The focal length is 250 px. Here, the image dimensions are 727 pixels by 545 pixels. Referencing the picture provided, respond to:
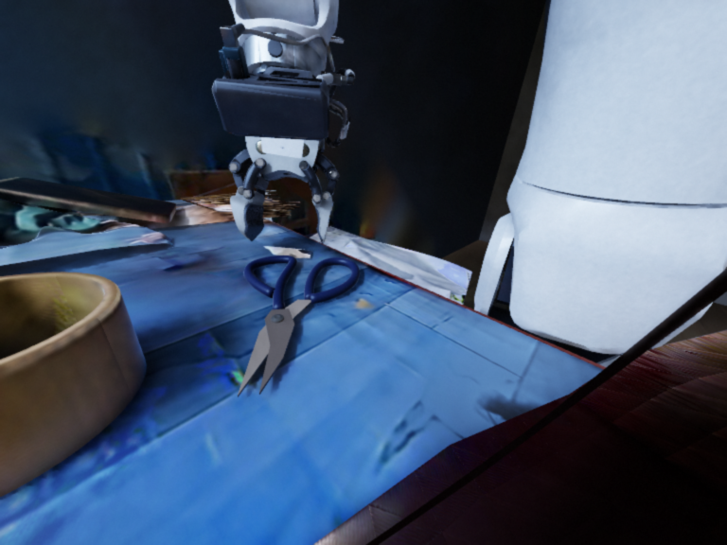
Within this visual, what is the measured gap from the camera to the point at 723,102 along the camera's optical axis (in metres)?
0.19

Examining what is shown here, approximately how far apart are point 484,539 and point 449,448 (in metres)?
0.03

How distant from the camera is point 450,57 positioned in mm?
1528

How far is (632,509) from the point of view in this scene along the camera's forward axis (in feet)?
0.30

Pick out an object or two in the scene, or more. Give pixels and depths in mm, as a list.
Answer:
- blue handled scissors (271, 342): 151 mm
- teal cloth (38, 237): 242 mm

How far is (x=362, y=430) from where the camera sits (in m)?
0.11

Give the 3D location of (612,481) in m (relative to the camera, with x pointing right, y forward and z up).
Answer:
(0.099, 0.098, -0.083)

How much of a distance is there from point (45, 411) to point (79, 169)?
34.51 inches

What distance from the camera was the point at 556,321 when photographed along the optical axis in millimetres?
324

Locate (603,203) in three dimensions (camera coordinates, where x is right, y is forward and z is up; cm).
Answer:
(24.5, 25.3, 7.0)

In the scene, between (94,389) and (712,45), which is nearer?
(94,389)

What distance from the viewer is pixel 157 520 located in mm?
82

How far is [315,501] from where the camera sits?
8.9 cm

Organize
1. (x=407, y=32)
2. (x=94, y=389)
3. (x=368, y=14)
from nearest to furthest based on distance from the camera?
1. (x=94, y=389)
2. (x=368, y=14)
3. (x=407, y=32)

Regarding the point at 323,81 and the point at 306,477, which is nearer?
the point at 306,477

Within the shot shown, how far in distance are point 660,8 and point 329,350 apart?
35.8cm

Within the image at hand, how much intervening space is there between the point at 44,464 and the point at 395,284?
21.8 centimetres

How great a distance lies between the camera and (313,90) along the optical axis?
0.15m
